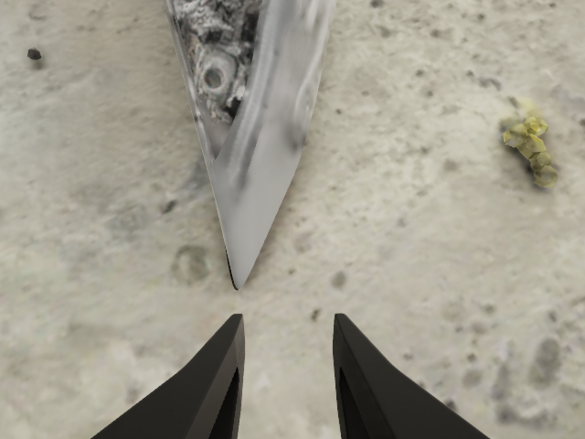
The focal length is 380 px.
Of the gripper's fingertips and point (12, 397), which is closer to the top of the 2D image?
The gripper's fingertips are closer to the top edge than point (12, 397).

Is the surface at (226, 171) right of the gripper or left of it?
For the surface at (226, 171), it's left.

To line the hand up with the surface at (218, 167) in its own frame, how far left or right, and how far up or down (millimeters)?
It's 37 mm left and 14 mm up in the gripper's frame.

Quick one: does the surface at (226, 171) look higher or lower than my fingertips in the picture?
The surface at (226, 171) is higher in the picture.

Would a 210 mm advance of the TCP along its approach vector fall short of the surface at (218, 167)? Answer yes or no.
No

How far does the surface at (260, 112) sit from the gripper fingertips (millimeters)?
Something like 125 mm.

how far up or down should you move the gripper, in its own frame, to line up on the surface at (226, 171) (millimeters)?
In the tool frame, the vertical correction needed to align with the surface at (226, 171) is 12 mm up.

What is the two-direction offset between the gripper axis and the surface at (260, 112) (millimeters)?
In the gripper's frame, pointing the fingers straight at the surface at (260, 112) calls for a shift of 14 mm left and 40 mm up.

